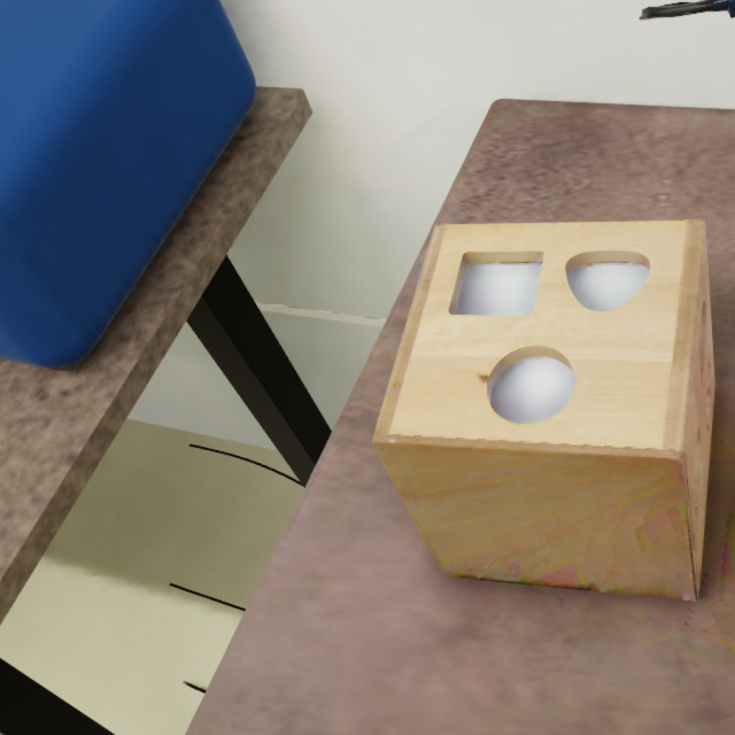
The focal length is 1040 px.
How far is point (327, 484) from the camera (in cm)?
63.3
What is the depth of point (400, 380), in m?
0.485
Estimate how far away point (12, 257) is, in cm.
65.2
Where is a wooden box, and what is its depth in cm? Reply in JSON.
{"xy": [570, 351], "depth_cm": 47.1}
